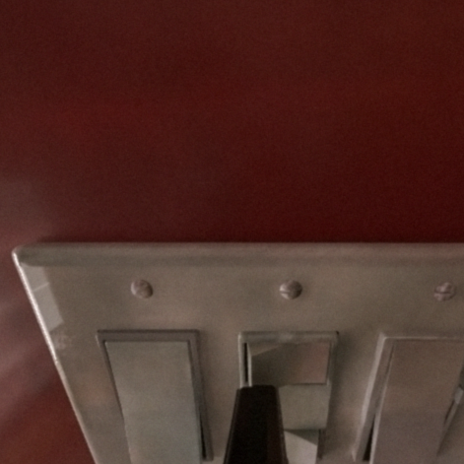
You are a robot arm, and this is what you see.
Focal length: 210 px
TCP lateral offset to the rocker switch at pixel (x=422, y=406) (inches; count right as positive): 2
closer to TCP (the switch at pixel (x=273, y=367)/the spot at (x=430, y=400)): switch at pixel (x=273, y=367)
